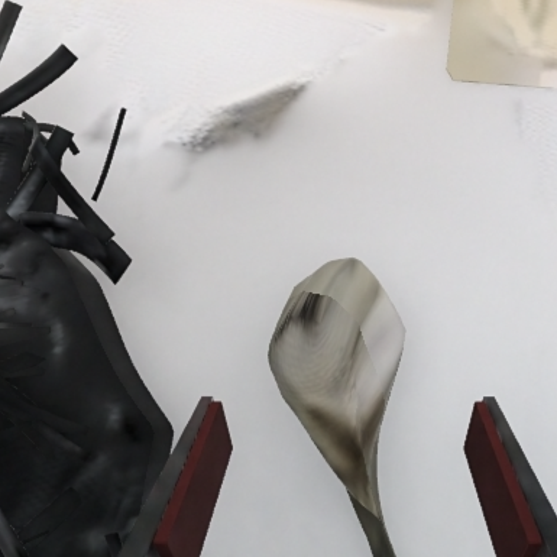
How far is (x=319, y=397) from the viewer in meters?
0.126

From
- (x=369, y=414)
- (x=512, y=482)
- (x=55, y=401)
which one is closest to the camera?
(x=512, y=482)

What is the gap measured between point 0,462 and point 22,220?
105 mm

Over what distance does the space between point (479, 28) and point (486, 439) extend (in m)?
0.269

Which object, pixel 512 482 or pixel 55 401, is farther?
pixel 55 401

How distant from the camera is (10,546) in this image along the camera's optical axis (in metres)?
0.123

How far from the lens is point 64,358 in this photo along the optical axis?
0.168 meters

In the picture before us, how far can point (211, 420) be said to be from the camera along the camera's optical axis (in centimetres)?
11.3

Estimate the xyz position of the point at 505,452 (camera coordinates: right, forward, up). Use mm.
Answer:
(62, 87, -47)

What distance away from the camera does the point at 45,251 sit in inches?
7.59

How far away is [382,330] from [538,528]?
0.270ft

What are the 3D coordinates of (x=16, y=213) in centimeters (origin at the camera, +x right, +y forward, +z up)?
(-11.4, 20.2, 2.8)

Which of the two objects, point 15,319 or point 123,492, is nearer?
point 123,492

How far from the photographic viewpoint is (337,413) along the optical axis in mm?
127

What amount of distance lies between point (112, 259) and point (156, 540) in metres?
0.128

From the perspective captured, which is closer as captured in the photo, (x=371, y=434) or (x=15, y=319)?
(x=371, y=434)

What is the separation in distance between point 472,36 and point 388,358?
0.230 metres

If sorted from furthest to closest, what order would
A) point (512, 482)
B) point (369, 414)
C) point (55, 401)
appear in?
point (55, 401)
point (369, 414)
point (512, 482)

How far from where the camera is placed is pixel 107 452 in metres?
0.151

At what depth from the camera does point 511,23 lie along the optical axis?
235 millimetres

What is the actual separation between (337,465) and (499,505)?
0.056 meters

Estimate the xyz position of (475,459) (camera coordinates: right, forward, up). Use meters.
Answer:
(0.062, 0.102, -0.056)

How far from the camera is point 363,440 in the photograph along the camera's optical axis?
0.130m
